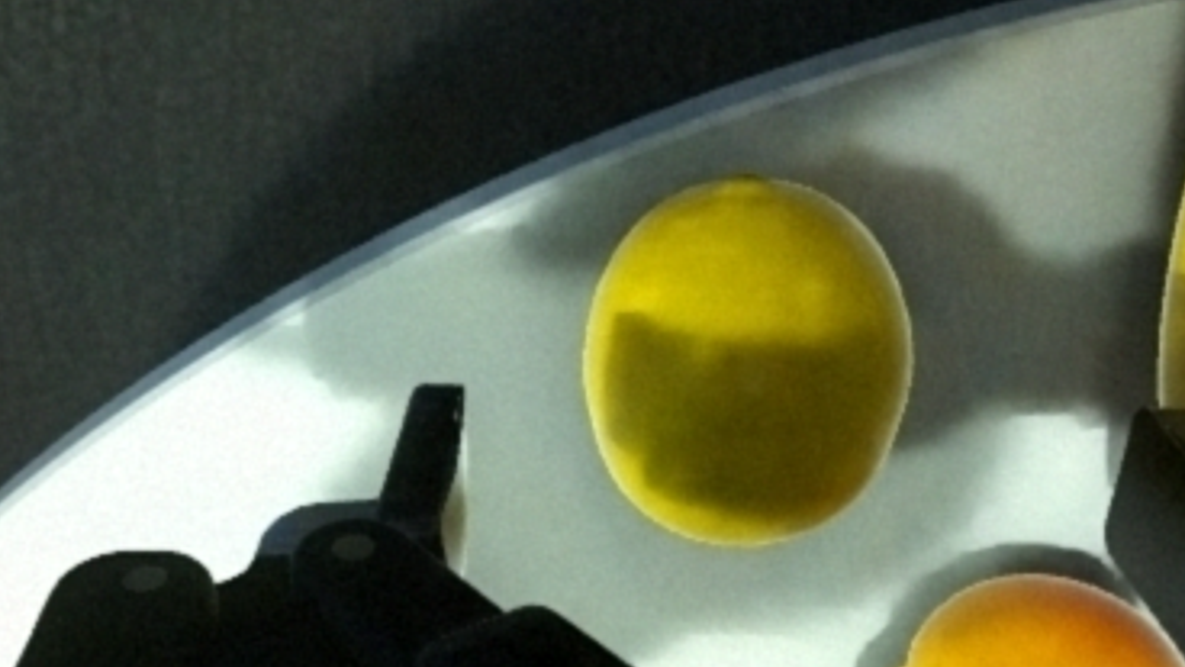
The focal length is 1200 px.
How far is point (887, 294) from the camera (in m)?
0.180
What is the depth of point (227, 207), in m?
0.982
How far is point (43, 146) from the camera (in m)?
0.962
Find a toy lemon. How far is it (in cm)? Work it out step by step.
Position in the image: (739, 381)
Endpoints: (747, 174), (747, 543)
Span in pixels = 543 - 174 = 369 px
Physical span: about 5.7 cm
Depth = focal length * physical span / span in pixels = 1200 * 5.7 / 369 = 18.5 cm
